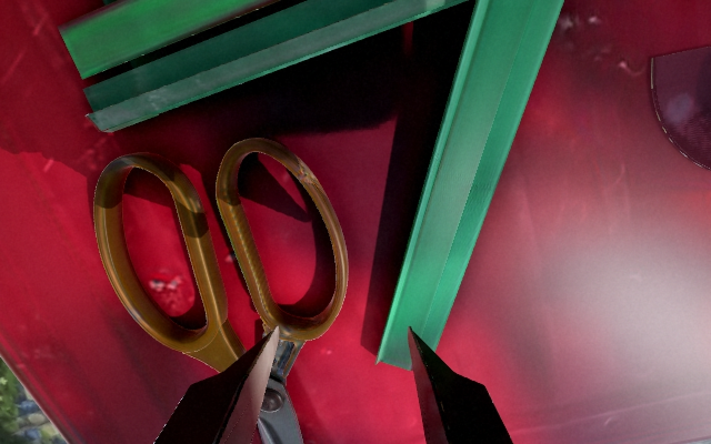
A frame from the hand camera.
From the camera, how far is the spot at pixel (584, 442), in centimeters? 17.6 centimeters
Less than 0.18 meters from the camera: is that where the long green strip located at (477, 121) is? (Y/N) Y
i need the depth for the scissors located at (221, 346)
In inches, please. 6.1 inches
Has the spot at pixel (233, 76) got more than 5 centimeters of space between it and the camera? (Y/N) Y
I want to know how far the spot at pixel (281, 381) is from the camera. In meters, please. 0.166 meters
